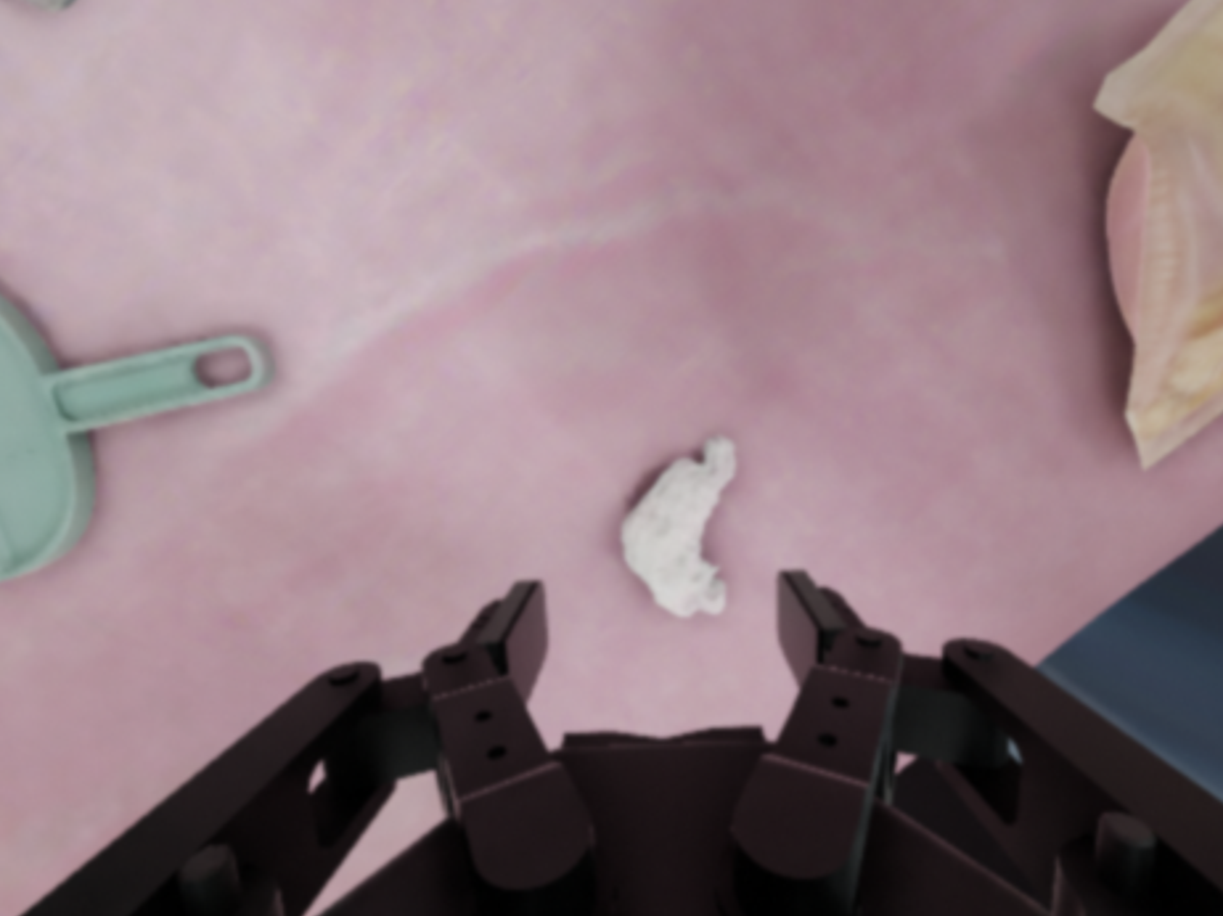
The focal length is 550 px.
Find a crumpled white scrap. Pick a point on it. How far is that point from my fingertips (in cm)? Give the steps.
Where the fingertips would meet: pixel (661, 612), depth ≈ 15.3 cm
Crumpled white scrap: pixel (689, 501), depth ≈ 21.1 cm
Forward = object depth - fingertip depth = 21.1 - 15.3 = 5.8 cm
Right of the fingertips ≈ 1.1 cm
Down from the fingertips ≈ -2.6 cm
Total distance = √(forward² + right² + down²) = √(5.8² + 1.1² + (-2.6)²) = 6.5 cm
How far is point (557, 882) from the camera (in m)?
0.052
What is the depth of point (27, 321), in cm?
21.0
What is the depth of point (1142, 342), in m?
0.191
